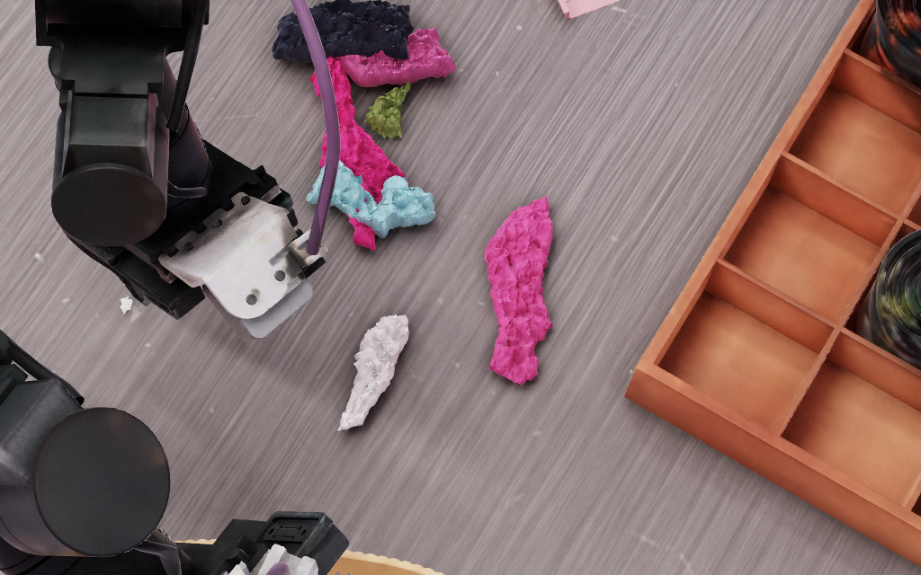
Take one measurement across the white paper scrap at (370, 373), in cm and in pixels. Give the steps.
Physical size ≈ 7.5 cm
Edges: (348, 428), (394, 315)
Size in pixels = √((394 - 348)² + (428 - 315)²) = 122 px
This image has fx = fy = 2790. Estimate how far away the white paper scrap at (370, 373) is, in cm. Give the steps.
Distance = focal length × physical size / size in pixels = 2790 × 7.5 / 122 = 171.5 cm
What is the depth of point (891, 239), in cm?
167.2
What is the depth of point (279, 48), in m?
1.71
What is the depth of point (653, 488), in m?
1.64
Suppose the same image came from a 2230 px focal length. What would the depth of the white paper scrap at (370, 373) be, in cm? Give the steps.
Distance = focal length × physical size / size in pixels = 2230 × 7.5 / 122 = 137.1 cm
